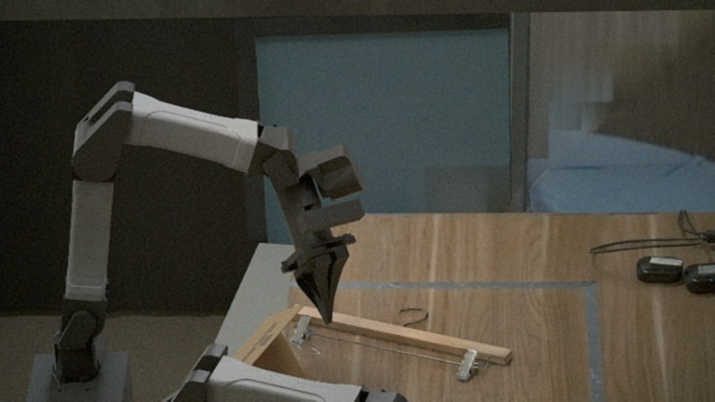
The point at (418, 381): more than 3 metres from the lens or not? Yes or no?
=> Yes
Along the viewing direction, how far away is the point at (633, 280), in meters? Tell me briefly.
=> 4.38 metres from the camera.
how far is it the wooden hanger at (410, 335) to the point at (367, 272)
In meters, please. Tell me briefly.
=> Looks like 0.22 metres.
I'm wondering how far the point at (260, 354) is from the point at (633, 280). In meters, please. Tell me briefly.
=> ~0.79 metres
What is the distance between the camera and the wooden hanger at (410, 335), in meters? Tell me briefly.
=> It's roughly 4.24 metres from the lens.
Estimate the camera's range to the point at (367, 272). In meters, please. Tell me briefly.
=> Its depth is about 4.43 metres.
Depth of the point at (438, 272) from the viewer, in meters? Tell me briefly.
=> Depth: 4.42 metres.
